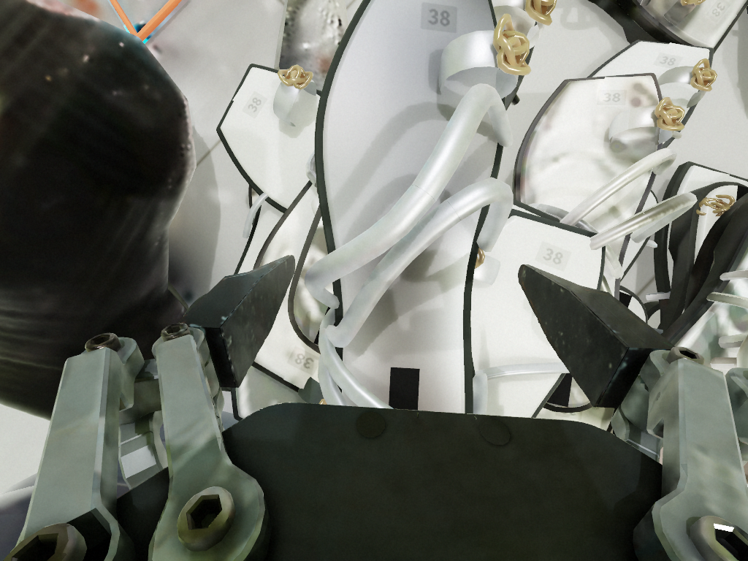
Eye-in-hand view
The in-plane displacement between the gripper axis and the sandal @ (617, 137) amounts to 16 centimetres right and 4 centimetres up.
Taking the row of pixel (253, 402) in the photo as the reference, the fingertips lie above it.
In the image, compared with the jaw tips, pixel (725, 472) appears lower.
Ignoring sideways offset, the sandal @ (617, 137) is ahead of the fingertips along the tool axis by 13 centimetres.
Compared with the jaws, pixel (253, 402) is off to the left.
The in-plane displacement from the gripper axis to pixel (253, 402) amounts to 10 centimetres left and 11 centimetres down.
